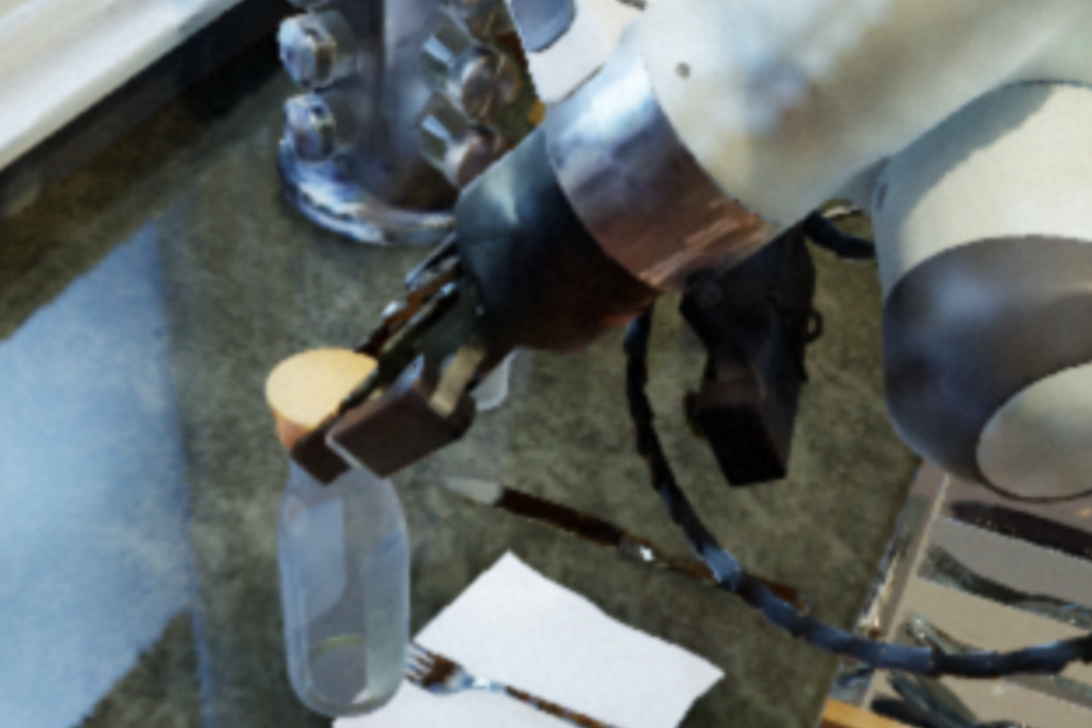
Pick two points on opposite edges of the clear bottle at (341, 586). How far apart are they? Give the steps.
Real size ~ 5.7 cm
Edges: (280, 586), (408, 586)
Apparent size = 408 - 280 = 128 px
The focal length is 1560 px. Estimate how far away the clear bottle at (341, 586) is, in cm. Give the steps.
Distance from the camera = focal length * real size / apparent size = 1560 * 5.7 / 128 = 69.5 cm
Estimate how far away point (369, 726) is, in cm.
79.4
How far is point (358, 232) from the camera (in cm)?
109.5
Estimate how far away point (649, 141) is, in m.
0.498
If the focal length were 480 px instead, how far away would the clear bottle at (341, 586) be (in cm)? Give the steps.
Distance from the camera = focal length * real size / apparent size = 480 * 5.7 / 128 = 21.4 cm
